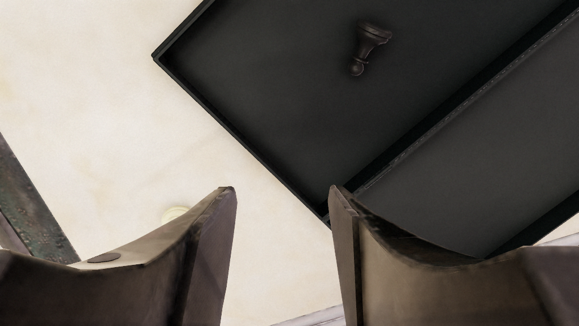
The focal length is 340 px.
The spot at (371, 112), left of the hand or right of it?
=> Right
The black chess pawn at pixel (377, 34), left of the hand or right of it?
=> Right
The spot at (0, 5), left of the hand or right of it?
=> Left
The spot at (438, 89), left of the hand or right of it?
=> Right
